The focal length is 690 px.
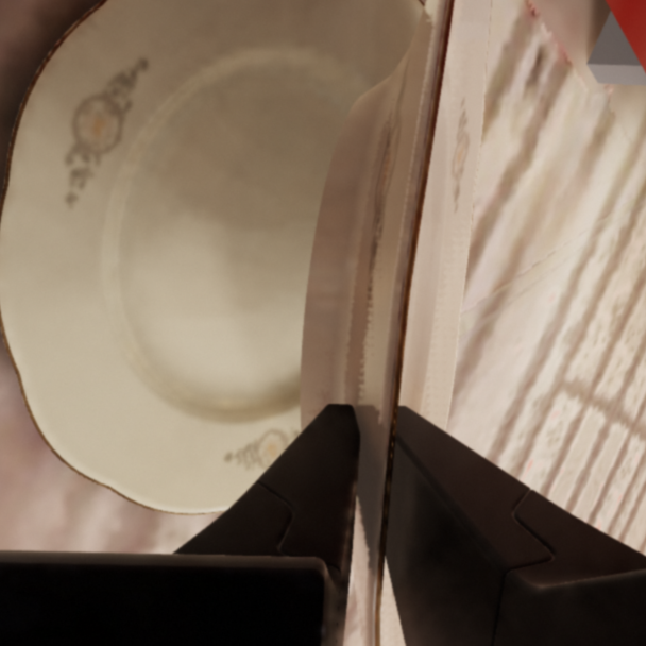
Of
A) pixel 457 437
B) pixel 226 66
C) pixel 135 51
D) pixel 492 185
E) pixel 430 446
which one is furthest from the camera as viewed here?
pixel 457 437

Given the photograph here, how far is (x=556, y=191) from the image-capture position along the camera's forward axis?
35.5 cm

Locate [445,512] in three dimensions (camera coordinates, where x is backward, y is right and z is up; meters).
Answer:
(-0.072, 0.013, -0.020)

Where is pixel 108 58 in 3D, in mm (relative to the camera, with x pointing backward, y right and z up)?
(-163, -51, 63)

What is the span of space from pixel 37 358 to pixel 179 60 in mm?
85

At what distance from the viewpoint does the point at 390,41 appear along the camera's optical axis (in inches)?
8.79

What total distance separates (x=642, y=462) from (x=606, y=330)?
0.18 m

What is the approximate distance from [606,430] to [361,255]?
0.44m

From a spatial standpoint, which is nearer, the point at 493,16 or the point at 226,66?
the point at 226,66

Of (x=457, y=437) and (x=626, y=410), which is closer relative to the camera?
(x=457, y=437)

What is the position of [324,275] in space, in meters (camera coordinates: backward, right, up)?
(-0.123, 0.000, 0.008)

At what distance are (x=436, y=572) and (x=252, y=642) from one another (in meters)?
0.04

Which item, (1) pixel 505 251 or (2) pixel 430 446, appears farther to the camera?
(1) pixel 505 251

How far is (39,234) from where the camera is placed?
0.16 meters

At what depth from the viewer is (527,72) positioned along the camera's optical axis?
1.015 feet

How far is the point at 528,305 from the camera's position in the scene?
370mm

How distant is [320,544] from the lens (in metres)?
0.06

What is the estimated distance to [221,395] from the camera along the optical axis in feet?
0.76

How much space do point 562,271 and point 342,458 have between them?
33.2 centimetres

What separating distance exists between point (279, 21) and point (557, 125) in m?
0.19

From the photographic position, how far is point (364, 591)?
96mm

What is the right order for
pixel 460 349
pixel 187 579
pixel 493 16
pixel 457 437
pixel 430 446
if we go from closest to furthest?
pixel 187 579 < pixel 430 446 < pixel 493 16 < pixel 460 349 < pixel 457 437

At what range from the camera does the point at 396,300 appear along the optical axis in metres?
0.08
